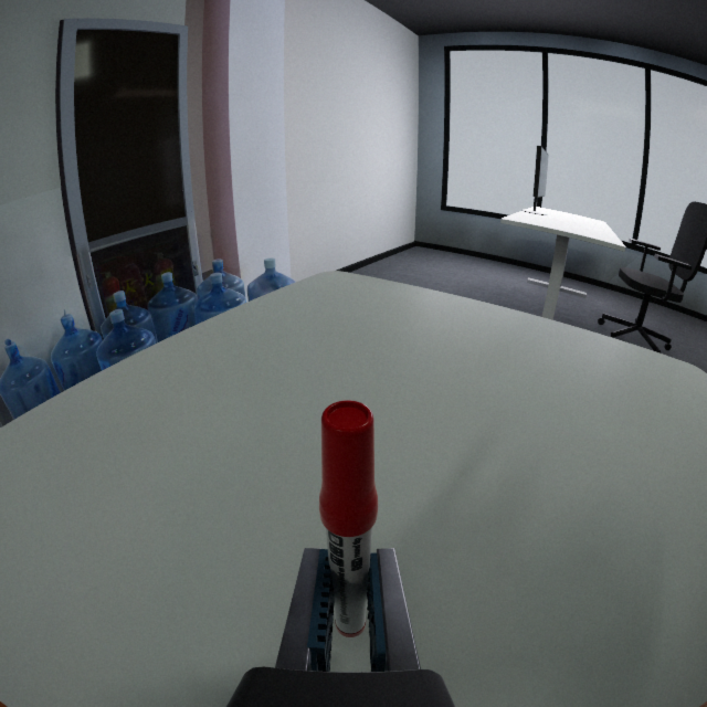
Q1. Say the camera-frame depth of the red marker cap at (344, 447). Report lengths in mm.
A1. 65 mm, roughly.

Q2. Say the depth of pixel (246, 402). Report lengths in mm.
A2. 320 mm, roughly.

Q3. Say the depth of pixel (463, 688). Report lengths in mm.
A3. 114 mm, roughly.

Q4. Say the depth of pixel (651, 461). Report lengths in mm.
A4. 231 mm, roughly.

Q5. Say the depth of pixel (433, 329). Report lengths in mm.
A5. 454 mm, roughly.

